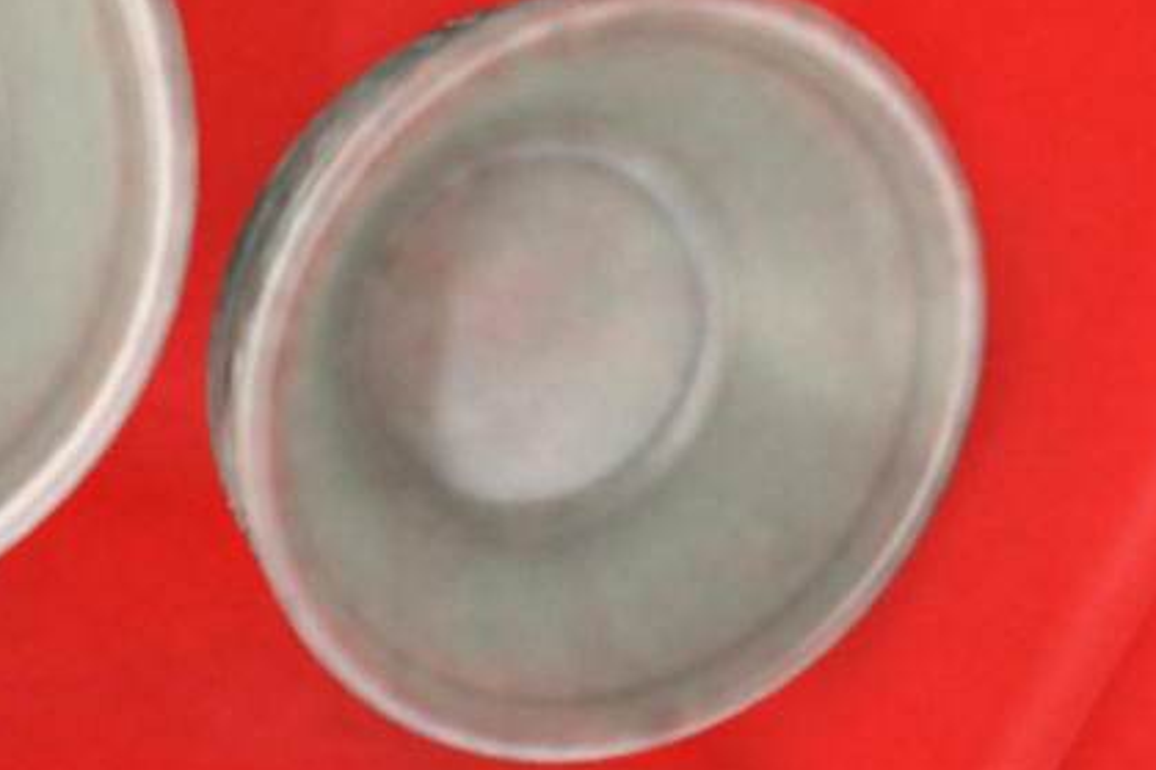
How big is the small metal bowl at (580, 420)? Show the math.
Real size ≈ 14.4 cm
Edge pixels: (320, 659), (904, 74)
Size in the image = √((904 - 320)² + (659 - 74)²) = 827 px
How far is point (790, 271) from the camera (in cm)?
25.4
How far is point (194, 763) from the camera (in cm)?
20.7
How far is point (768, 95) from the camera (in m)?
0.216
